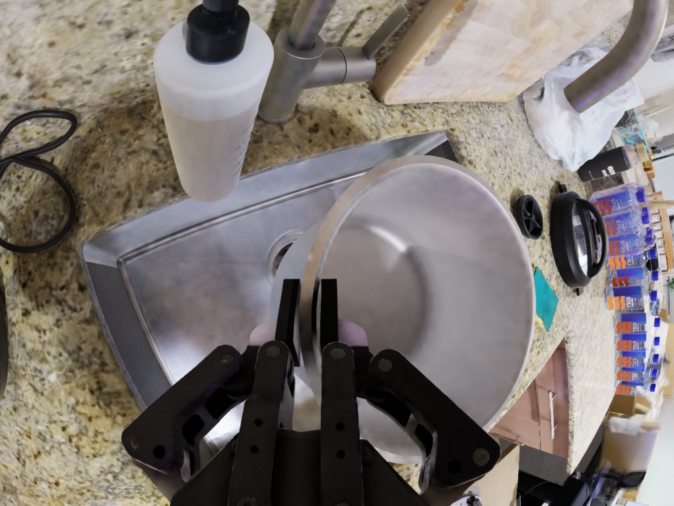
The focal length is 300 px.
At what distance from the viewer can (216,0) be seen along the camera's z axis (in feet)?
0.252

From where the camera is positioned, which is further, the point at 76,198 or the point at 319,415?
the point at 319,415

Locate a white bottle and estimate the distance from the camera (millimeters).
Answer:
(214, 102), 115 millimeters

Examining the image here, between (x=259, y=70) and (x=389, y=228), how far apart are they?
216mm

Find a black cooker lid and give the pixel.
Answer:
(566, 230)

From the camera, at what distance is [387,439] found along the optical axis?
0.152m

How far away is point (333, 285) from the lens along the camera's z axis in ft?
0.446

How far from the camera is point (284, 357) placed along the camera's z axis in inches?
4.05

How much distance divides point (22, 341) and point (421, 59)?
1.738 ft

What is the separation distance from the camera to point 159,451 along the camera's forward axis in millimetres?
72

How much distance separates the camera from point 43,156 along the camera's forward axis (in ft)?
0.643

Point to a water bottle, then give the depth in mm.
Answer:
(625, 324), 638 mm

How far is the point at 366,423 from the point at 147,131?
1.097ft

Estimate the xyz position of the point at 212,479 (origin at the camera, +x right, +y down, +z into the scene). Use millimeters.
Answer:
(-38, 69, 66)

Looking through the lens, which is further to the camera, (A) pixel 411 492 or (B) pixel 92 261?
(B) pixel 92 261

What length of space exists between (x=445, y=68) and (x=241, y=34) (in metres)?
0.313

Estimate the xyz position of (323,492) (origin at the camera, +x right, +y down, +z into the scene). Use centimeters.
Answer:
(-0.4, 6.4, 6.2)

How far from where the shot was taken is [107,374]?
20.9 centimetres

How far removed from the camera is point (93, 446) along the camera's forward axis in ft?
0.606
